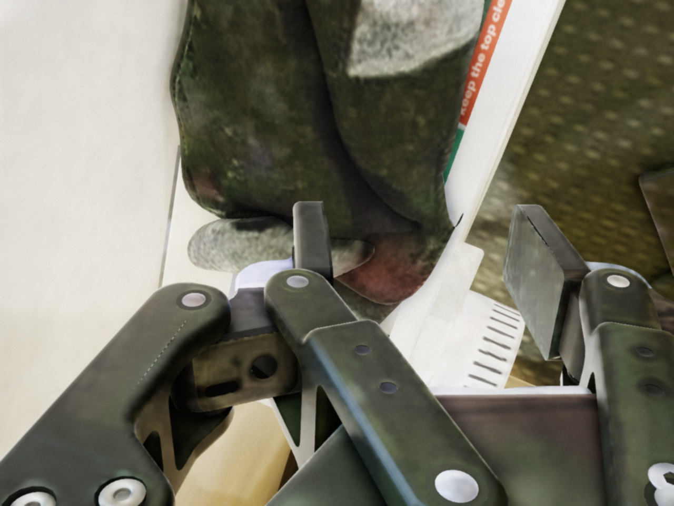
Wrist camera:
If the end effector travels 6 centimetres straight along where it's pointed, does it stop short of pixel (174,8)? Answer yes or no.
Yes.
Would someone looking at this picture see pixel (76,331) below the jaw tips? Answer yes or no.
Yes.
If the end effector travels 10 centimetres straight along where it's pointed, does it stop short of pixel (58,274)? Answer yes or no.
No.
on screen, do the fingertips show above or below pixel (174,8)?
In the image, the fingertips are below pixel (174,8).
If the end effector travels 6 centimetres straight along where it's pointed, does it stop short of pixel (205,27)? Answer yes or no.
Yes.
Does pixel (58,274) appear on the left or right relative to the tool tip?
Looks like left.
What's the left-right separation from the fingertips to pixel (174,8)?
Just about 0.072 metres left.
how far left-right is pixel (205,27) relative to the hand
About 0.060 metres left, I think.
